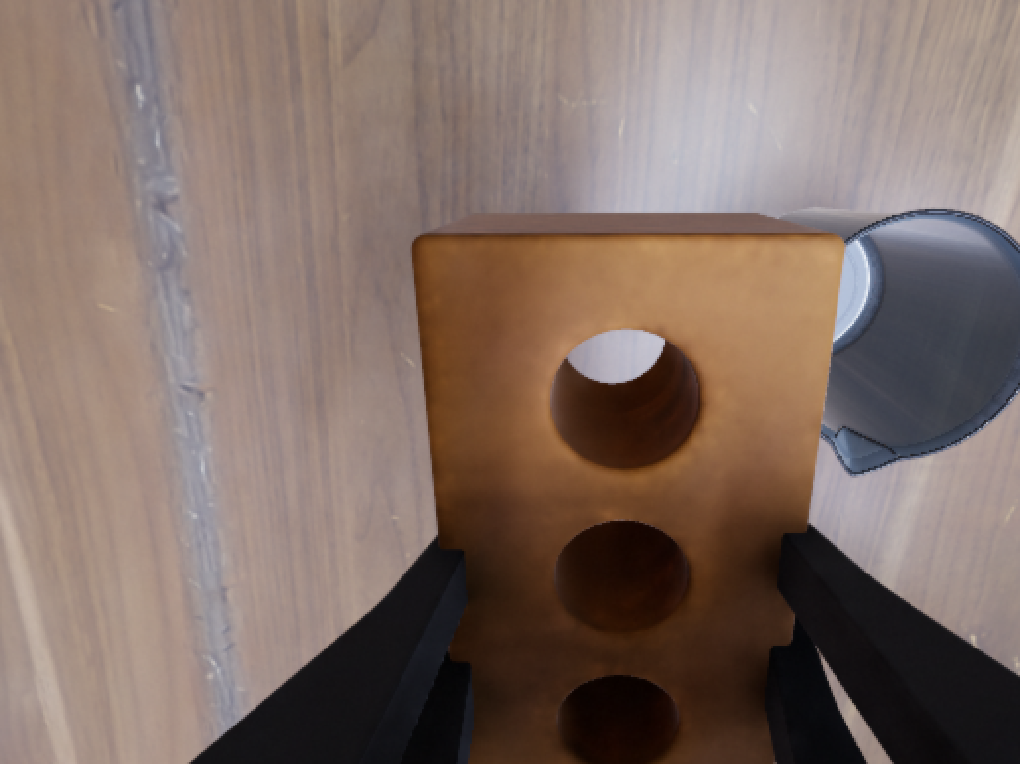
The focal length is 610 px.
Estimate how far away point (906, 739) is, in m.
0.059
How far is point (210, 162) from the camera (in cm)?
25.4
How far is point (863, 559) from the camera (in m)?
0.317
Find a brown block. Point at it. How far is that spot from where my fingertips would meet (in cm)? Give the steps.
Where the fingertips would meet: pixel (615, 515), depth ≈ 11.3 cm
Brown block: pixel (671, 628), depth ≈ 9.5 cm
Forward = object depth - fingertip depth = 9.5 - 11.3 = -1.8 cm
Right of the fingertips ≈ 0.8 cm
Down from the fingertips ≈ 1.4 cm
Total distance = √(forward² + right² + down²) = √((-1.8)² + 0.8² + 1.4²) = 2.4 cm
